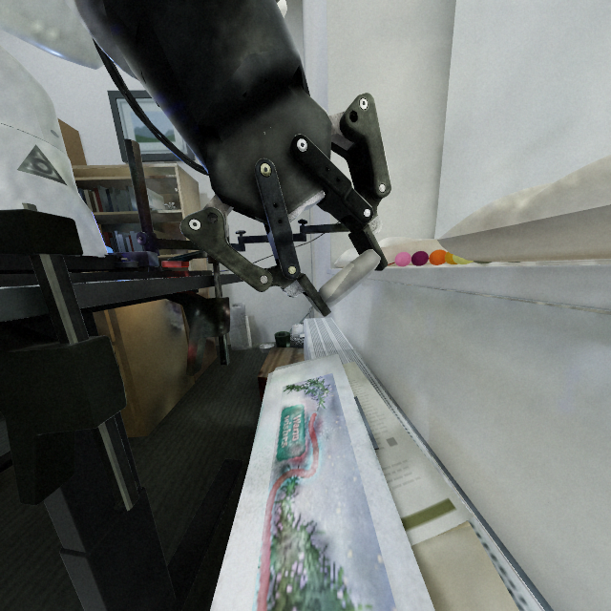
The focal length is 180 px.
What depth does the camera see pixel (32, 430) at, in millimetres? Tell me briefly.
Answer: The range from the camera to pixel (32, 430) is 130 millimetres.
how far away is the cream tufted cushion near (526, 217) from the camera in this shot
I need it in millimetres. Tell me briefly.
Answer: From the lens, the cream tufted cushion near (526, 217) is about 134 millimetres away.
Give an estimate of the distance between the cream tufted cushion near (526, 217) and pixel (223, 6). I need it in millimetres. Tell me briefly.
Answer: Going straight from the cream tufted cushion near (526, 217) to pixel (223, 6) covers 210 millimetres.
